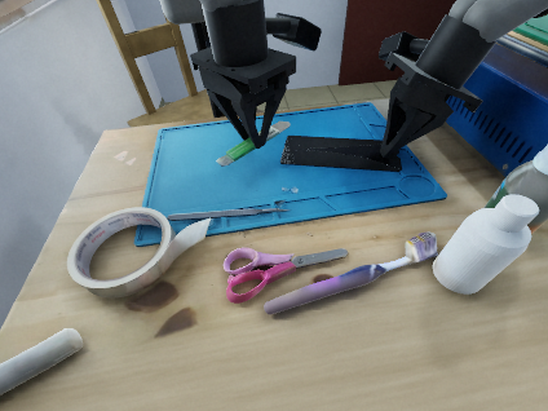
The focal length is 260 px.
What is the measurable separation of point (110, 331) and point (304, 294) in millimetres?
174

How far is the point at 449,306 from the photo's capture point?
218 mm

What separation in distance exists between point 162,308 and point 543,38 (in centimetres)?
49.8

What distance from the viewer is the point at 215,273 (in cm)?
25.9

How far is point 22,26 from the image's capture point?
107.1cm

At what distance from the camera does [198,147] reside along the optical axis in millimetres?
422

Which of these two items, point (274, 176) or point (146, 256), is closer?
point (146, 256)

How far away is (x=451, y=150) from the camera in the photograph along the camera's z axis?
38.2cm

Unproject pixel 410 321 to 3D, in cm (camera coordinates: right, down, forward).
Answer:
(11.7, 10.1, 21.1)

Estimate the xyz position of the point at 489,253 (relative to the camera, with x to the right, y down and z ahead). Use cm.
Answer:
(15.7, 3.7, 18.4)

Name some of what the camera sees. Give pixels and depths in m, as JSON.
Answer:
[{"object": "white masking tape roll", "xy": [144, 274], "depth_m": 0.241}, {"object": "pink scissors", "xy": [270, 260], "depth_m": 0.256}, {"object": "white bottle", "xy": [463, 252], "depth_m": 0.200}]

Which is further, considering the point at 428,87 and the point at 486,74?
the point at 486,74

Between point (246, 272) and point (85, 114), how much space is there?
144.2 cm

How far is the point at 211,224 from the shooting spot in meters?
0.303

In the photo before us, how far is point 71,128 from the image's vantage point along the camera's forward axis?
120.4 cm

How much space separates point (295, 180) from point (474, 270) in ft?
0.716

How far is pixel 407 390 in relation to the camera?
0.173 meters

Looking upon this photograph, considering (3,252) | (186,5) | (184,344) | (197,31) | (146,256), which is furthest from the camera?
(3,252)
